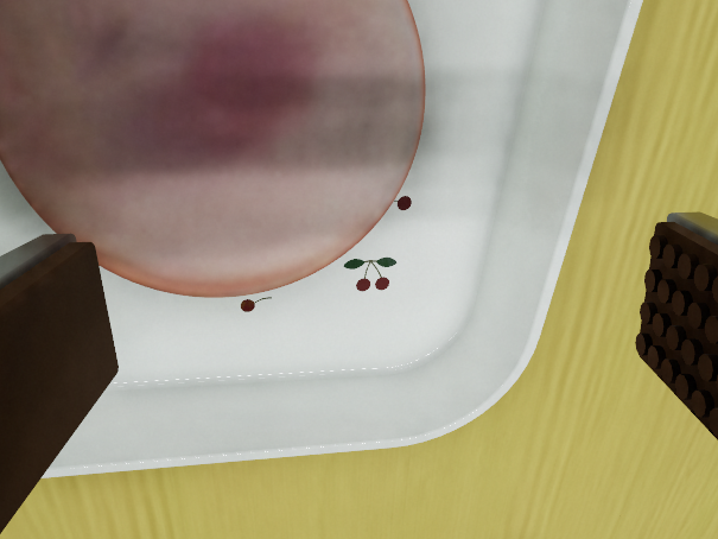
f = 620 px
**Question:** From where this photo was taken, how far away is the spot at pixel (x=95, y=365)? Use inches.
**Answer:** Approximately 3.3in.

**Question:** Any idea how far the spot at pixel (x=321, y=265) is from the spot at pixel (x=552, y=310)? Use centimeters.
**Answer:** Just about 7.4cm.

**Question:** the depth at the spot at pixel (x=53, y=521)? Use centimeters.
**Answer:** Looks like 17.8cm.

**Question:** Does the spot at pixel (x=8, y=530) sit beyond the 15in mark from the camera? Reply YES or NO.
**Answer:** NO

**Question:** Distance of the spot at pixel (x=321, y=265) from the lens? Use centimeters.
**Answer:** About 14.4cm from the camera.

